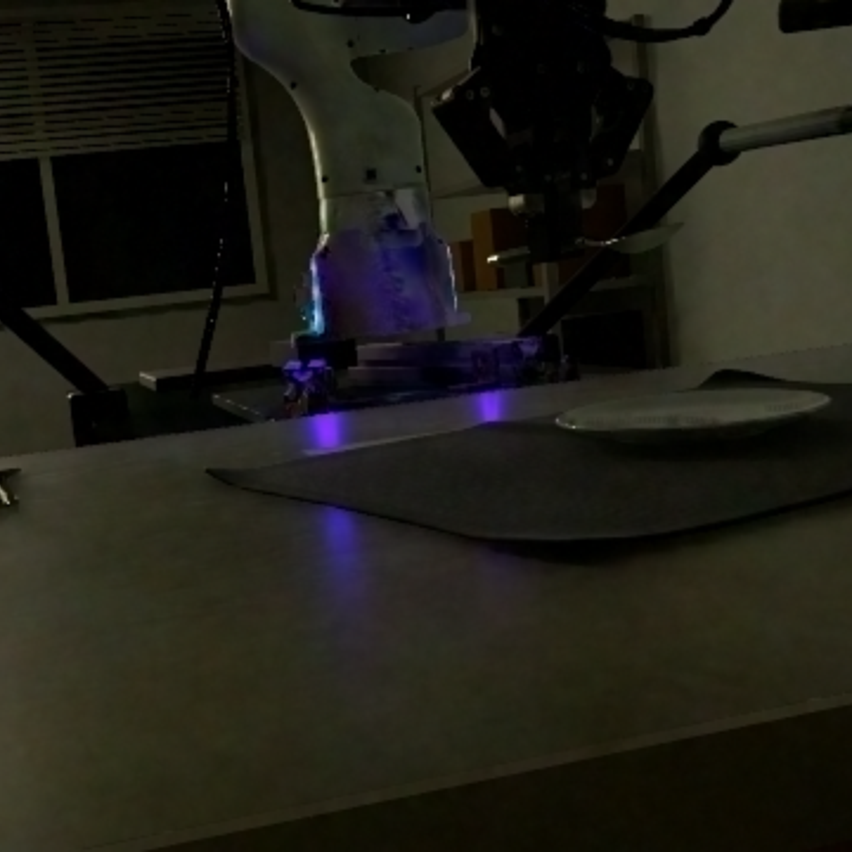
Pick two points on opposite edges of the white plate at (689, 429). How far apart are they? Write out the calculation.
Actual size: about 12.9 cm
Opposite edges: (556, 424), (820, 411)
Size in pixels = sqrt((820 - 556)^2 + (424 - 411)^2) = 264 px
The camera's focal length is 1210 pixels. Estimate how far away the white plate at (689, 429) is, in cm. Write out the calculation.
Distance = focal length * actual size / size in pixels = 1210 * 12.9 / 264 = 59.1 cm
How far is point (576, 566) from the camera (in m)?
0.414
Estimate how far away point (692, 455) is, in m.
0.592
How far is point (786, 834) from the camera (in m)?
0.267
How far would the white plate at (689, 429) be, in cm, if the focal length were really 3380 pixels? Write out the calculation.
Distance = focal length * actual size / size in pixels = 3380 * 12.9 / 264 = 165.2 cm
